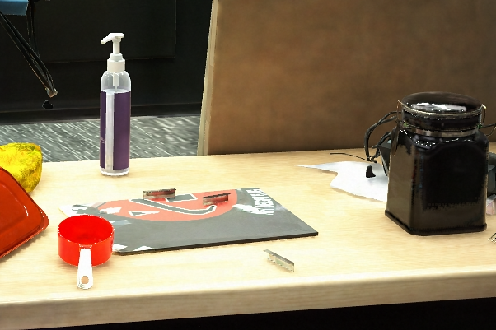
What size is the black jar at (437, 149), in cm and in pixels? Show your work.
Physical size ≈ 19.8 cm
Opposite edges: (435, 235), (439, 91)
Size in pixels = √((439 − 435)² + (235 − 91)²) = 144 px
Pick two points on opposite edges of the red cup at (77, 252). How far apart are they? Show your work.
Physical size ≈ 7.0 cm
Opposite edges: (57, 252), (111, 252)
Size in pixels = 111 − 57 = 54 px
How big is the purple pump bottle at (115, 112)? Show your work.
Physical size ≈ 15.5 cm
Opposite edges: (115, 72), (115, 175)
Size in pixels = 175 − 72 = 103 px
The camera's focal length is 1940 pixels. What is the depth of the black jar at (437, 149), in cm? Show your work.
Distance from the camera = focal length × physical size ÷ size in pixels = 1940 × 19.8 ÷ 144 = 266.8 cm
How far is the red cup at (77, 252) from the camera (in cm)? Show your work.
Distance from the camera = focal length × physical size ÷ size in pixels = 1940 × 7.0 ÷ 54 = 251.5 cm
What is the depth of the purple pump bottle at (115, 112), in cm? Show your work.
Distance from the camera = focal length × physical size ÷ size in pixels = 1940 × 15.5 ÷ 103 = 291.9 cm
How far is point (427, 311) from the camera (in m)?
2.509
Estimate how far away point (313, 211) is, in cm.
273.6
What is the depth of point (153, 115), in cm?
386.8
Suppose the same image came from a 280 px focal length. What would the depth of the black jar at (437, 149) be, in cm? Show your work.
Distance from the camera = focal length × physical size ÷ size in pixels = 280 × 19.8 ÷ 144 = 38.5 cm
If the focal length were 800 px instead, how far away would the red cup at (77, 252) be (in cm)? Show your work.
Distance from the camera = focal length × physical size ÷ size in pixels = 800 × 7.0 ÷ 54 = 103.7 cm
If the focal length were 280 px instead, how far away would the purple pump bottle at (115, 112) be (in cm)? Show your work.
Distance from the camera = focal length × physical size ÷ size in pixels = 280 × 15.5 ÷ 103 = 42.1 cm
